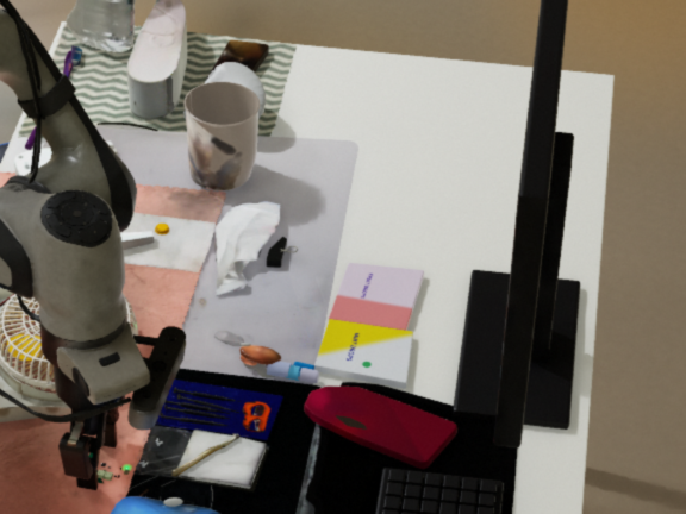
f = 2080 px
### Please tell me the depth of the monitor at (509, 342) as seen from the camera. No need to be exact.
2.0 m from the camera.

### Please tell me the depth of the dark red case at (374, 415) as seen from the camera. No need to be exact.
2.3 m from the camera.

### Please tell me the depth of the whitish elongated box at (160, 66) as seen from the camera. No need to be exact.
2.7 m from the camera.

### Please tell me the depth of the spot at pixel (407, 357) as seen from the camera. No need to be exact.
2.4 m from the camera.

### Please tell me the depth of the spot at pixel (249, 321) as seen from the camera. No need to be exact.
2.4 m from the camera.

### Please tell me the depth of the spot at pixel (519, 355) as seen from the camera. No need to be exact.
2.0 m from the camera.

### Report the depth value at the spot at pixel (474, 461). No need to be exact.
Somewhere near 2.3 m.

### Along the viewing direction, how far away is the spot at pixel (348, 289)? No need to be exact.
Roughly 2.4 m.

